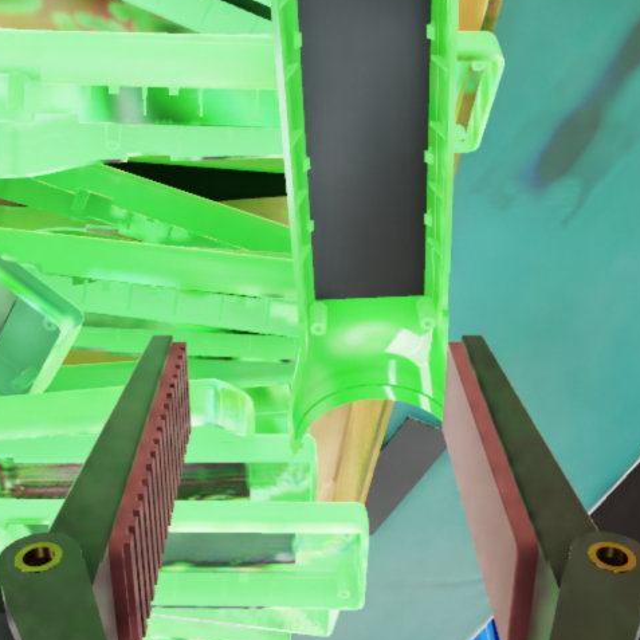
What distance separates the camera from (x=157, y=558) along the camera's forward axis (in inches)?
6.02

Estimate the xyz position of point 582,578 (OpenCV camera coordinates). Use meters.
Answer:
(0.033, 0.032, 0.114)

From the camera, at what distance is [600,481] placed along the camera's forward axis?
52.7cm

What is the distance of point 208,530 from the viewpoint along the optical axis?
0.29m

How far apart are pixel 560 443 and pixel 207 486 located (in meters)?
0.25

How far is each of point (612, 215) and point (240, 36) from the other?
0.797ft

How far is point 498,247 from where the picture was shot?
0.43 meters

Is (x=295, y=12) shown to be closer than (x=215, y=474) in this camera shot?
Yes

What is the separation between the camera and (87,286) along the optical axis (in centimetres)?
33.3

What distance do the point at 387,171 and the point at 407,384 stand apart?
83mm

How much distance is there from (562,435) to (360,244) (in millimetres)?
299

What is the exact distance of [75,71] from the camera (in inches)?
9.25

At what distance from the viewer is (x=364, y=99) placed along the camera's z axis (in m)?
0.22

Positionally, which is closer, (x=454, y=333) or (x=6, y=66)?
(x=6, y=66)

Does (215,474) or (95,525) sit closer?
(95,525)

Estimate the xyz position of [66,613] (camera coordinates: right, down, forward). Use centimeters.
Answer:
(-3.0, 3.5, 10.7)

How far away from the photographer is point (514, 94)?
0.39 metres

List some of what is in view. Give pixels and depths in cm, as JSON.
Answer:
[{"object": "black panel", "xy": [379, 173], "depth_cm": 23.5}, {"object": "green housing", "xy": [306, 536], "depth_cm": 31.6}]
